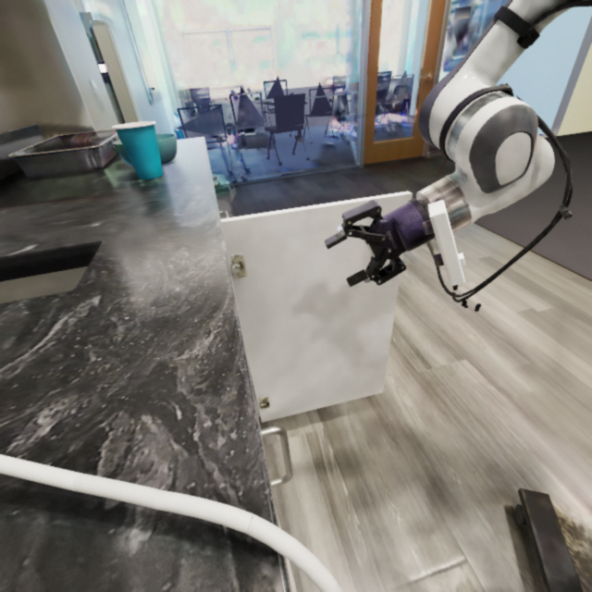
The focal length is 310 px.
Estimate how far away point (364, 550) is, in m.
0.835
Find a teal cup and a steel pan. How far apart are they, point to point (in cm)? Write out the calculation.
Teal cup: at (142, 138), depth ≈ 71.5 cm
Steel pan: at (99, 153), depth ≈ 90.5 cm
Offset across the image ≈ 22.6 cm
Depth offset = 90.5 - 71.5 = 19.0 cm
Straight-line distance = √(offset across the image² + depth offset²) = √(22.6² + 19.0²) = 29.5 cm
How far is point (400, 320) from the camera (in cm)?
157.9
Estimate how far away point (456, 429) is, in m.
1.091
